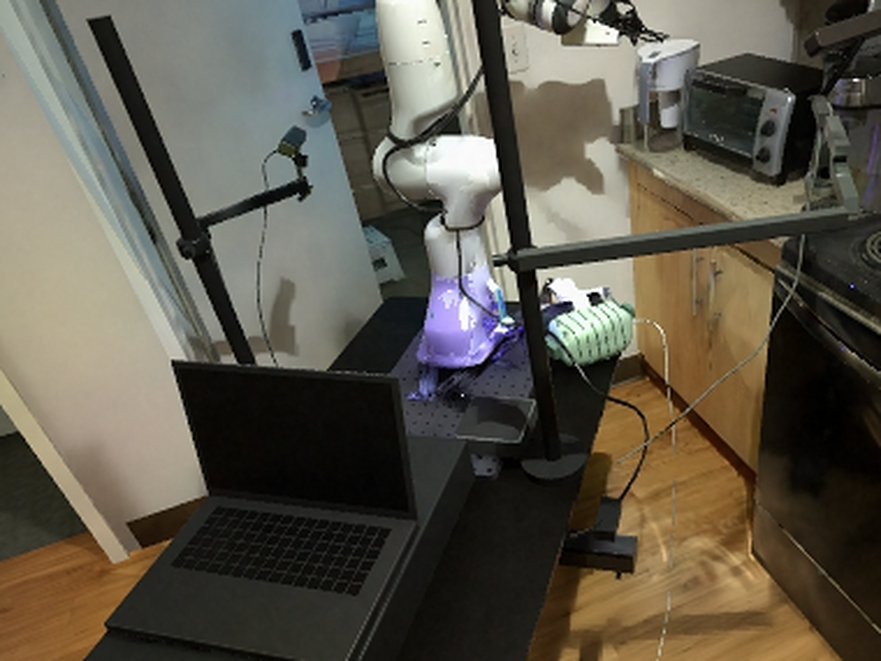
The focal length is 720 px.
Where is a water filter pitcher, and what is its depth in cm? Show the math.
Position in the image: (659, 82)
Edge pixels: (668, 55), (668, 152)
Apparent span = 152 - 55 = 97 px
Actual span ≈ 25.0 cm
Depth = focal length · actual span / apparent span = 720 · 25.0 / 97 = 185.6 cm
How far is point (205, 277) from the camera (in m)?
1.121
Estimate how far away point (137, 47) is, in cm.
183.9
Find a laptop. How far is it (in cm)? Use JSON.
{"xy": [318, 541], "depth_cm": 98.3}
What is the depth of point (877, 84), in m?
1.335
